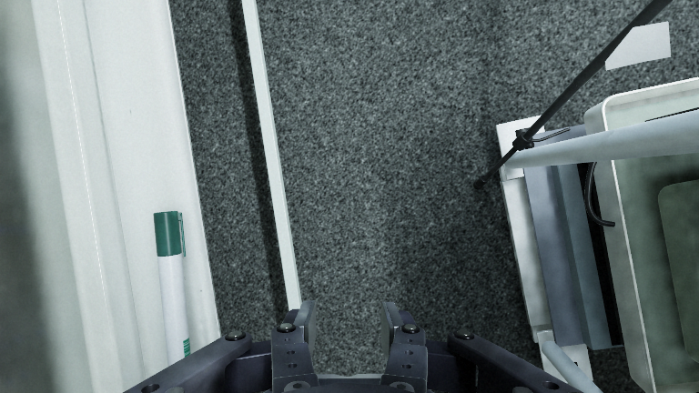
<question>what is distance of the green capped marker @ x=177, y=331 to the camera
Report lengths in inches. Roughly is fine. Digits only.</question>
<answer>11</answer>
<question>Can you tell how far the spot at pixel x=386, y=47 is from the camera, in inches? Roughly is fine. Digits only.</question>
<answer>37</answer>
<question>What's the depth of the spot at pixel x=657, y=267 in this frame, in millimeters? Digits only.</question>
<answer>688</answer>
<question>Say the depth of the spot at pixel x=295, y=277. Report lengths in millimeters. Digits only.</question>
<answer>753</answer>
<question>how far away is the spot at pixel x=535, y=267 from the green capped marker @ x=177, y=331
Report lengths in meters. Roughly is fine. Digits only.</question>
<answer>0.82</answer>
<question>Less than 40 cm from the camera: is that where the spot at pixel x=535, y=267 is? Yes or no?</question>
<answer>no</answer>
